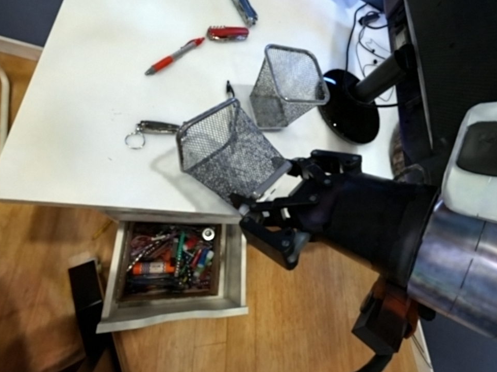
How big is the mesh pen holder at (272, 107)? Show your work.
Physical size ≈ 13.5 cm
Edge pixels: (269, 43), (296, 119)
Apparent size = sqrt((296 - 269)^2 + (119 - 43)^2) = 81 px
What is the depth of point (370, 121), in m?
0.520
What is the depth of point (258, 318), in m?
1.008
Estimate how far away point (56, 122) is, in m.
0.279
